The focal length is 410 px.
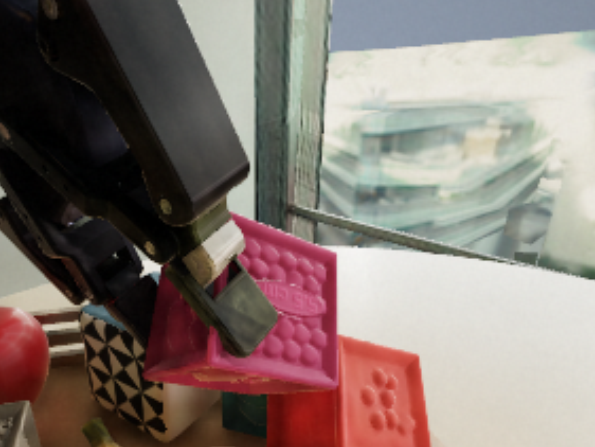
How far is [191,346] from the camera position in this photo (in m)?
0.135

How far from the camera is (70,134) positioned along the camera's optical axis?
112 millimetres

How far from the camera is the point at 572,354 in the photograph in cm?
38.4

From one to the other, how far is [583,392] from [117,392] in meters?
0.332

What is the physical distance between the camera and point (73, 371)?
0.943ft

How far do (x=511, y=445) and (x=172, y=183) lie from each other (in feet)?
0.919

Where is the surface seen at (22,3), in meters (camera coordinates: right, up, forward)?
(-0.073, 0.057, 0.106)

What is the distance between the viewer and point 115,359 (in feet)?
0.736

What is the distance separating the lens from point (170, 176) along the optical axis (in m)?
0.093

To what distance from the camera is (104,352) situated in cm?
22.8

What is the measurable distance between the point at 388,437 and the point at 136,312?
0.122 metres

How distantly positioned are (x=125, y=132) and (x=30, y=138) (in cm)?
3.9

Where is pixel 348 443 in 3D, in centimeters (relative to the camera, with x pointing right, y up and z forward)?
(1.9, -9.1, 16.4)

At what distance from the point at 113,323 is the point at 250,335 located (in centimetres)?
13.7

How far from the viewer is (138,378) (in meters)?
0.220

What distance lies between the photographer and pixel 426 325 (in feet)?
1.369

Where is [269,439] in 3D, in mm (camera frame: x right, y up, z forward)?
(-15, -108, 192)
